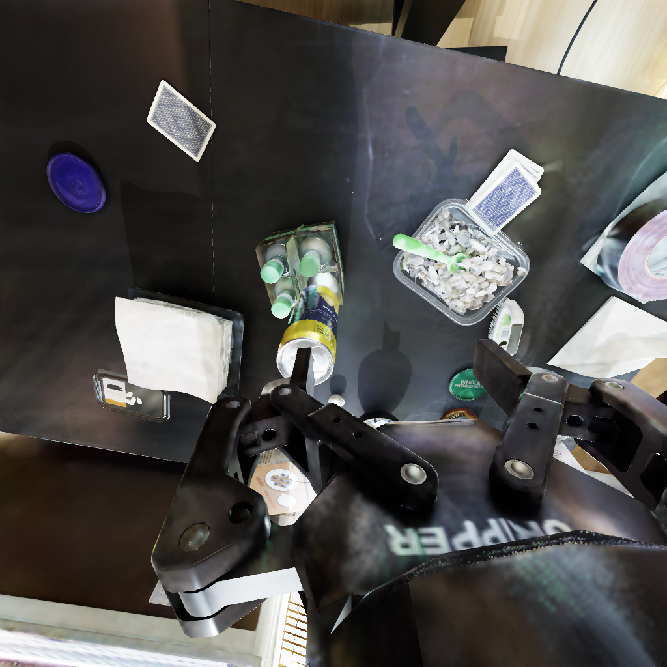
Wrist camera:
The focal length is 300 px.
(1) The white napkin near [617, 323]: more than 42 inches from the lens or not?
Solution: no
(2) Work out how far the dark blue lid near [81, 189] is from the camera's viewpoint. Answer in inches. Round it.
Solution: about 20 inches
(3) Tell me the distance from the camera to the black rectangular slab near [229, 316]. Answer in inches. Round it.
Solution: about 22 inches
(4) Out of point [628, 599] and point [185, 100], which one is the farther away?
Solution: point [185, 100]
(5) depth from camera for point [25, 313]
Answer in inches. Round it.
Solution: about 25 inches
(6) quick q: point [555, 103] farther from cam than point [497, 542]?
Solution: yes
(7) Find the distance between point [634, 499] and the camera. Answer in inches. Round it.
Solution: about 3 inches
